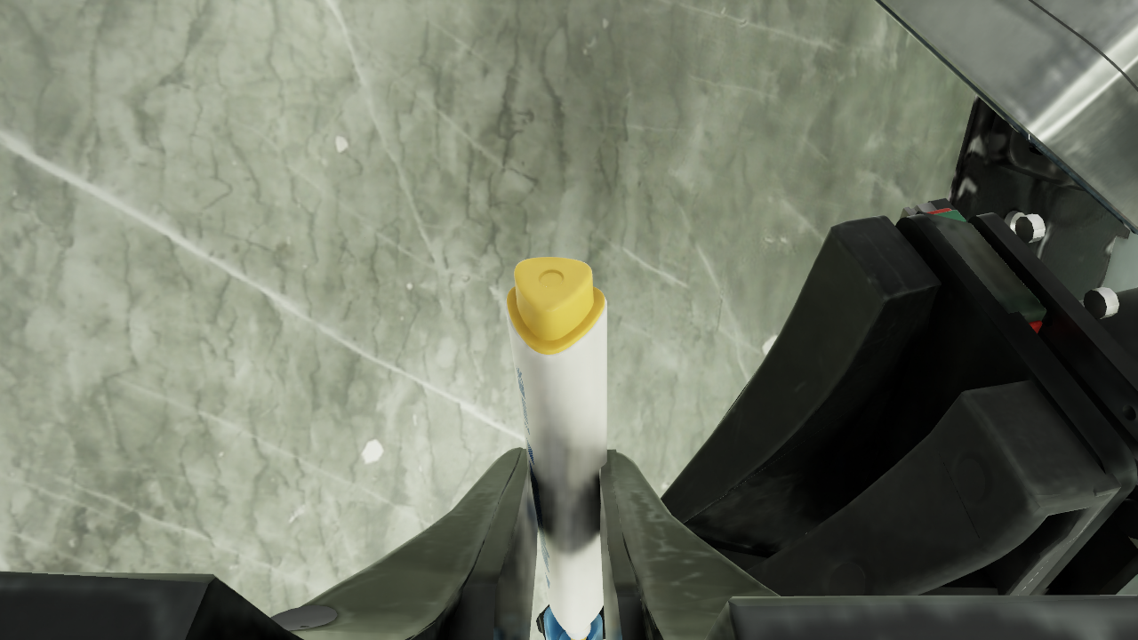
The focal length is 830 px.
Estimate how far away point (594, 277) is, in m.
0.293
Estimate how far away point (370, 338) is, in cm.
26.4
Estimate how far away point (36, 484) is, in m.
0.233
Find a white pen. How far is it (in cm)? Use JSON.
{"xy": [561, 377], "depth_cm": 10.8}
